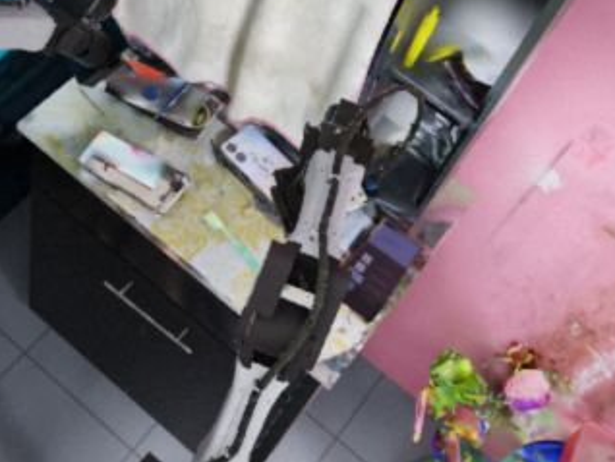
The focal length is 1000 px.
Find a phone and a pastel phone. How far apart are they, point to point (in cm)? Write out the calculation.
Phone: at (383, 269), depth ≈ 152.5 cm
Pastel phone: at (244, 165), depth ≈ 158.8 cm
Offset across the image ≈ 26.0 cm
Depth offset = 158.8 − 152.5 = 6.3 cm
Distance = √(offset across the image² + depth offset²) = √(26.0² + 6.3²) = 26.8 cm
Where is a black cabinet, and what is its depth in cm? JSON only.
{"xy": [165, 267], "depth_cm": 155.7}
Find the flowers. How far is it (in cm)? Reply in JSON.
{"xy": [445, 389], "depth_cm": 166.6}
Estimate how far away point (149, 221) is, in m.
1.52
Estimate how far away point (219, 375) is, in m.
1.68
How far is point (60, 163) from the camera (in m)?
1.57
